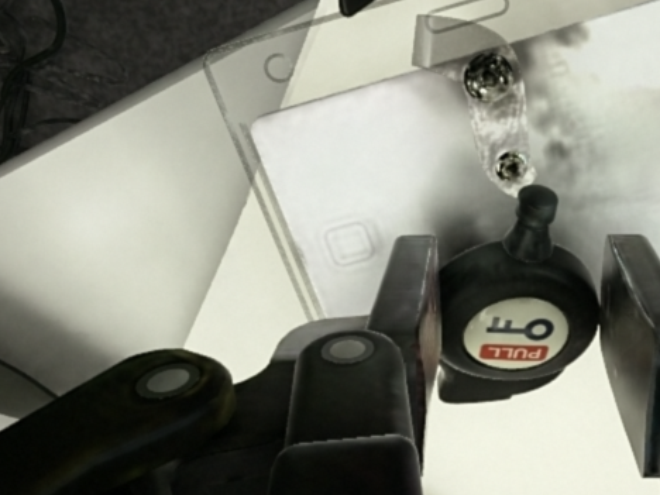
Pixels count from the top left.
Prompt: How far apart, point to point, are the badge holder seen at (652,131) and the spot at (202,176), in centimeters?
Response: Just about 12.2cm.

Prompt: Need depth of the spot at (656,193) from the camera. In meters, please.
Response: Roughly 0.125m.

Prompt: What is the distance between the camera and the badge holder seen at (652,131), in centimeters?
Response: Roughly 12.1cm.

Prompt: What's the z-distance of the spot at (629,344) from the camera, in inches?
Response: It's roughly 3.7in from the lens.

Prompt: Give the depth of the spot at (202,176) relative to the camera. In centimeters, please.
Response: Maybe 20.2cm.

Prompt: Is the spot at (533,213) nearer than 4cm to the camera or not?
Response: nope

